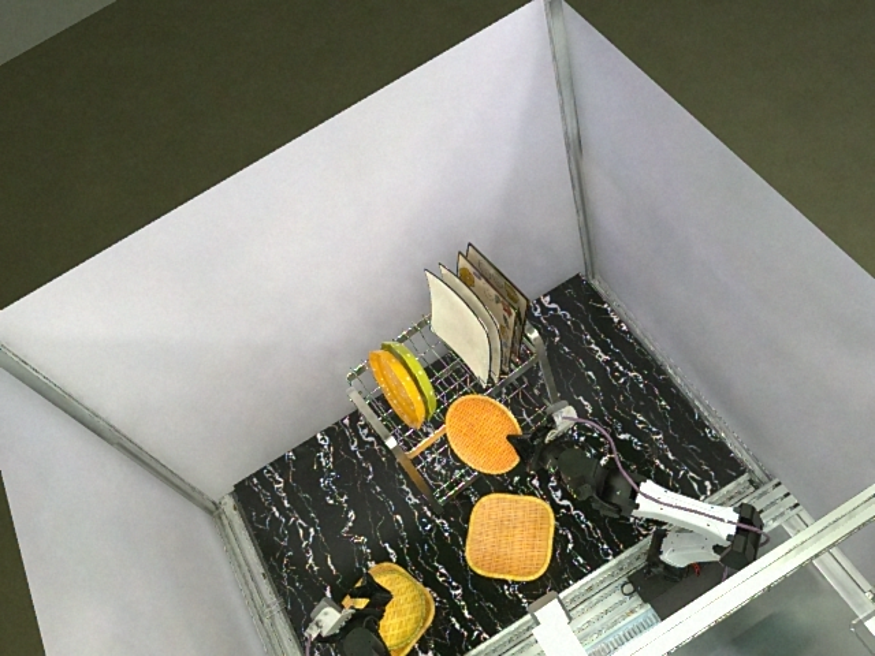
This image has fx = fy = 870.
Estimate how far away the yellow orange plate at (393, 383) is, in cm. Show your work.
Actual size ≈ 18.4 cm
Edges: (377, 351), (420, 426)
Size in the image = √((420 - 377)² + (426 - 351)²) = 86 px
Distance = focal length · actual size / size in the image = 870 · 18.4 / 86 = 186.1 cm
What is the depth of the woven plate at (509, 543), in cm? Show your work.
Actual size ≈ 20.0 cm
Edges: (469, 531), (552, 542)
Size in the image = √((552 - 469)² + (542 - 531)²) = 84 px
Distance = focal length · actual size / size in the image = 870 · 20.0 / 84 = 207.1 cm
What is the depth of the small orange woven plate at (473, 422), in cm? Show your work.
Actual size ≈ 17.8 cm
Edges: (453, 403), (515, 465)
Size in the image = √((515 - 453)² + (465 - 403)²) = 88 px
Distance = focal length · actual size / size in the image = 870 · 17.8 / 88 = 176.0 cm
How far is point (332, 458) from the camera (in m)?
2.31
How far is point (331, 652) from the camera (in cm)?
205.1
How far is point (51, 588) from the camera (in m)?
1.33
